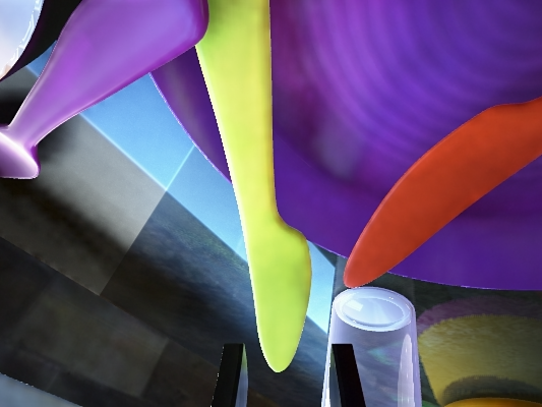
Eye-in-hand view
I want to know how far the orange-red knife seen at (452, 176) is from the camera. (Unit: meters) 0.092 meters
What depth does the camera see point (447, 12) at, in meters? 0.080 meters
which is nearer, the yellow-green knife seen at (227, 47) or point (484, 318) the yellow-green knife seen at (227, 47)
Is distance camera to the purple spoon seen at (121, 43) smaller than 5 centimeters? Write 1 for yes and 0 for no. 0
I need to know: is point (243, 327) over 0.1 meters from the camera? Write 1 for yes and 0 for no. 1
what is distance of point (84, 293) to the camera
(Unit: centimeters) 25.1 centimeters
